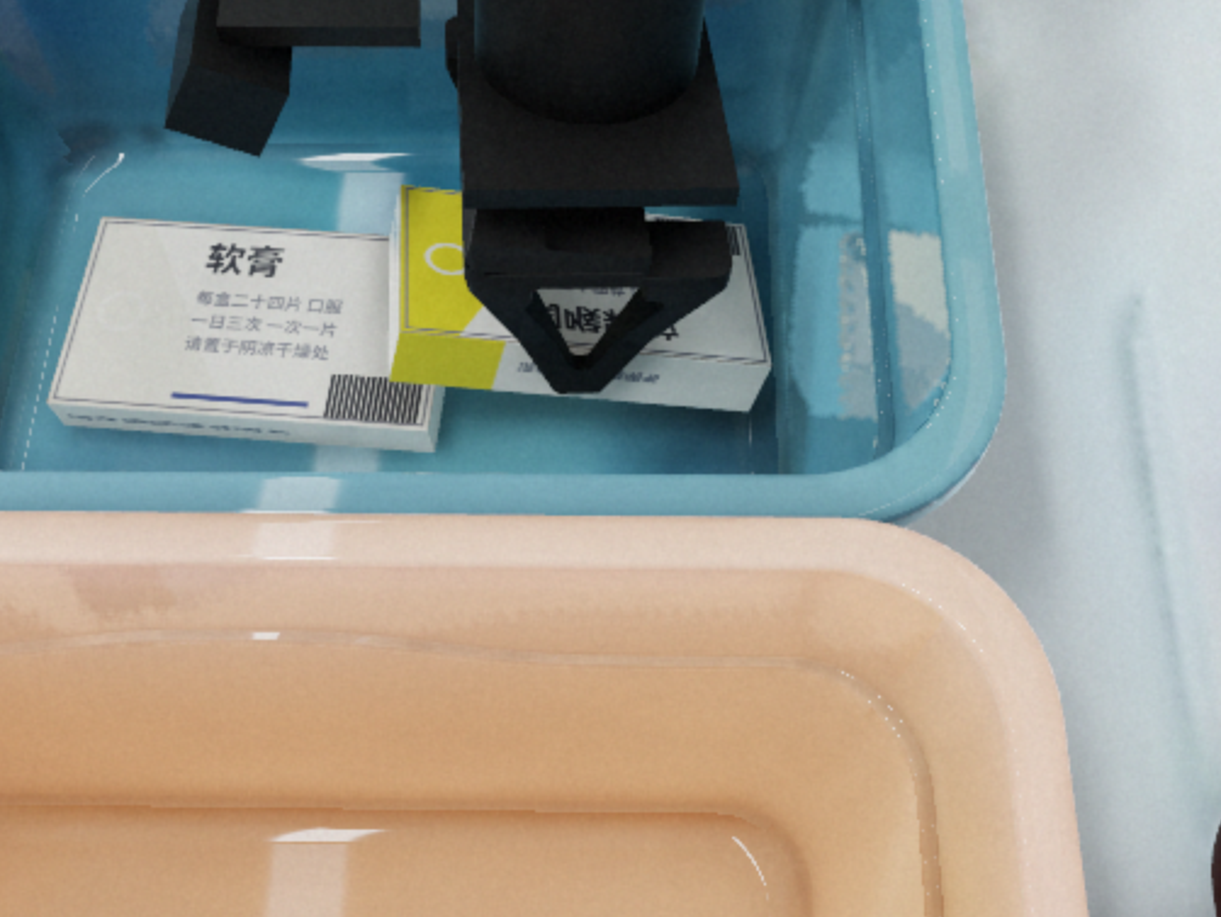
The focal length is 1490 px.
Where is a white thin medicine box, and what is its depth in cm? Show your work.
Position in the image: (266, 300)
Edge pixels: (242, 437), (258, 226)
Size in the image = sqrt((258 - 242)**2 + (437 - 226)**2) = 212 px
Physical size ~ 7.3 cm
Distance from the camera = focal length * physical size / size in the image = 1490 * 7.3 / 212 = 51.3 cm
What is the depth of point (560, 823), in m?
0.424
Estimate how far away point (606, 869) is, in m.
0.420
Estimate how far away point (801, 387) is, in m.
0.453
